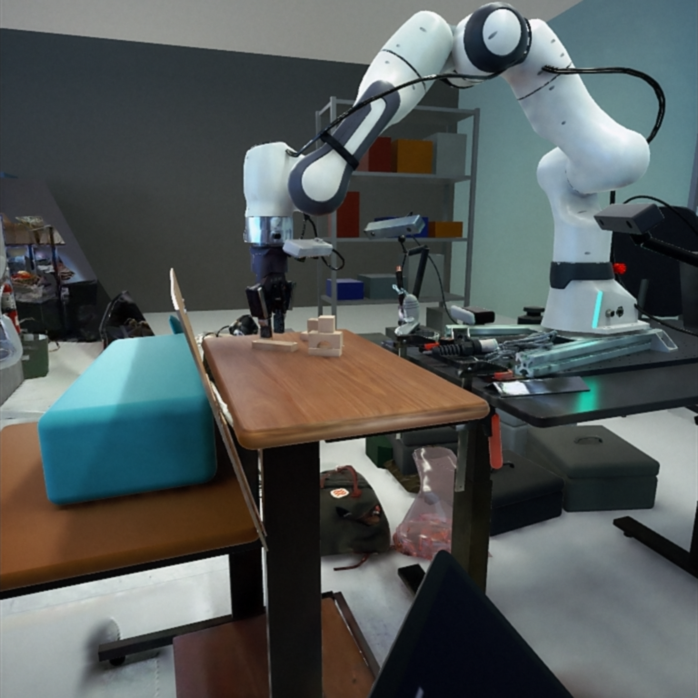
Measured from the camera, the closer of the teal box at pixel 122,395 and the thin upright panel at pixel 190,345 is the thin upright panel.
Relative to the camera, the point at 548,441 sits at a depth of 200.3cm.
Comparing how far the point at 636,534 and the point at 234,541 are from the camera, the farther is the point at 636,534.
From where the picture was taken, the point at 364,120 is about 85.6cm away.
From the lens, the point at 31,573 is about 57.3cm away.
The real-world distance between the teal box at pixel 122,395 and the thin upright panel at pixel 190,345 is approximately 27.3cm.
